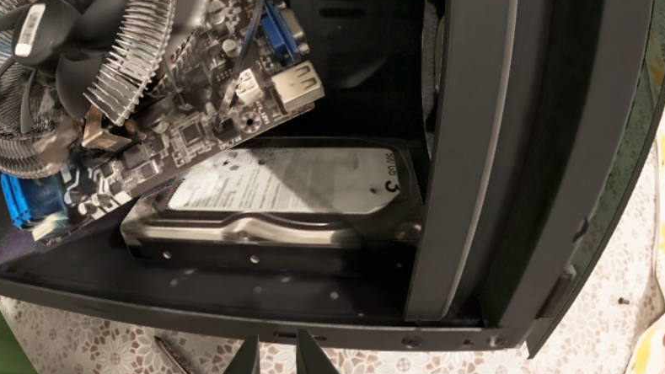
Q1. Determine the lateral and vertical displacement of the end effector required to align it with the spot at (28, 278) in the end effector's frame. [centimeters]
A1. Left: 14 cm, down: 2 cm.

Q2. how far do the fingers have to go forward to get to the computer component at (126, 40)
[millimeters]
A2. 50 mm.

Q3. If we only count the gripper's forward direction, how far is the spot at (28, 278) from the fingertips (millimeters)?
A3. 60 mm.

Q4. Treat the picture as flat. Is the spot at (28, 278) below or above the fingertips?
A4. Above.

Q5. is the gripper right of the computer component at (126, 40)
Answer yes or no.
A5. Yes.

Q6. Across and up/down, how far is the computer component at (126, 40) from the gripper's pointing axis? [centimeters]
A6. Left: 5 cm, up: 9 cm.

